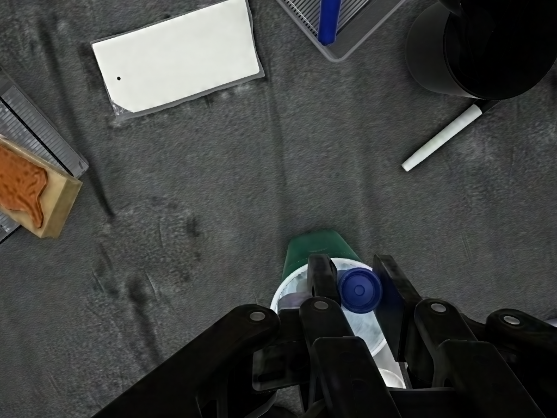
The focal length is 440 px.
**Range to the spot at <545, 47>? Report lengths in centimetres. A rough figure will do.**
Looks like 31 cm.

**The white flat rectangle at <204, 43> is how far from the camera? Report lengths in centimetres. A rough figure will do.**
Somewhere near 38 cm.

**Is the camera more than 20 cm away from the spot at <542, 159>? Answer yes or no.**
yes

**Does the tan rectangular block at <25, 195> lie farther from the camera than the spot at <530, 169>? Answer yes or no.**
no

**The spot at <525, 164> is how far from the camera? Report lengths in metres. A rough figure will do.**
Around 0.43 m.

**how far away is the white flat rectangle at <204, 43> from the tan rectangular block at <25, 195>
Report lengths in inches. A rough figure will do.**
Close to 8 in.

